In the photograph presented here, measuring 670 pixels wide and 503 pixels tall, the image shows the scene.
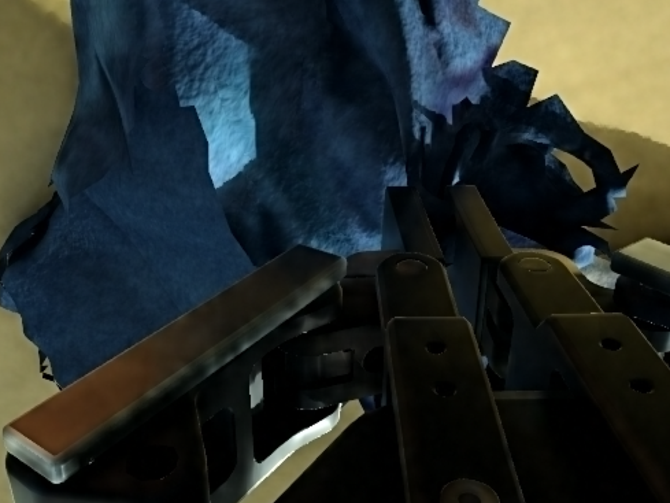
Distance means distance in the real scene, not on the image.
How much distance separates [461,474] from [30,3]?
269 mm

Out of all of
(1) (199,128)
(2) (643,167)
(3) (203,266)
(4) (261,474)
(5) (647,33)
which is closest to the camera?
(4) (261,474)

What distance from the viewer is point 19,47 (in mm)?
292

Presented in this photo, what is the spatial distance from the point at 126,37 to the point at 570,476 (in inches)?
6.25

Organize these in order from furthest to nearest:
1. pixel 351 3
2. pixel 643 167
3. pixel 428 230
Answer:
pixel 643 167
pixel 351 3
pixel 428 230

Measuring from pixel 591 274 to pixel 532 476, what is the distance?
246 mm

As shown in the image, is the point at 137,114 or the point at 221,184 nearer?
the point at 221,184

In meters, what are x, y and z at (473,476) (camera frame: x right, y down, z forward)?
(0.014, 0.024, 0.079)

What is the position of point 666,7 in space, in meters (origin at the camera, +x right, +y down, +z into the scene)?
(0.124, -0.091, 0.284)

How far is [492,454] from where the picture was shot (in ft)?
0.270

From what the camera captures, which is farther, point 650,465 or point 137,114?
point 137,114

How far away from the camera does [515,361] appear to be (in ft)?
0.402

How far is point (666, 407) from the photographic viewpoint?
9.0cm

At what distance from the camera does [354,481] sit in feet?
0.286

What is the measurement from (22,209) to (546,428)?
0.290m

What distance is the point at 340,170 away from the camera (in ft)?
0.660

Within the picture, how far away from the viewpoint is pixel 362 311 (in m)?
0.126

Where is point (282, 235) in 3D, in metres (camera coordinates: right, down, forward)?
(-0.014, -0.004, 0.201)

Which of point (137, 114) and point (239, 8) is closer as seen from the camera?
point (239, 8)

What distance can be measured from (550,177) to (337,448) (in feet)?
0.439

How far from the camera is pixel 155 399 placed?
9.2 centimetres

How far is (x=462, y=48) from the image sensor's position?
18.8 centimetres

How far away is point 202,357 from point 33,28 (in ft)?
0.776
